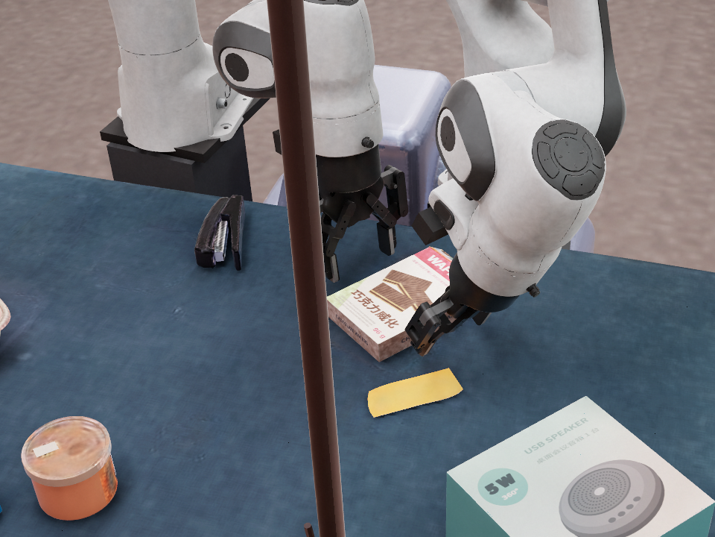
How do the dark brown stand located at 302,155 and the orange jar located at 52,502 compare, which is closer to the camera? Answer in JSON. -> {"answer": "dark brown stand"}
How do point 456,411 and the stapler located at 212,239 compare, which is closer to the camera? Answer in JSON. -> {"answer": "point 456,411"}
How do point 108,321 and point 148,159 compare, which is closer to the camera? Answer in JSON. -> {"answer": "point 108,321"}
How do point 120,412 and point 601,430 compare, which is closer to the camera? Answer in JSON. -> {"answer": "point 601,430"}
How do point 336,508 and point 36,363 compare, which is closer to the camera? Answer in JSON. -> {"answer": "point 336,508"}
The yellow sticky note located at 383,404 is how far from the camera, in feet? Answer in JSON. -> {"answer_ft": 4.0}
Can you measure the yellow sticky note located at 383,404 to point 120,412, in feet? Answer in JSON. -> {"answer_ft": 0.9}
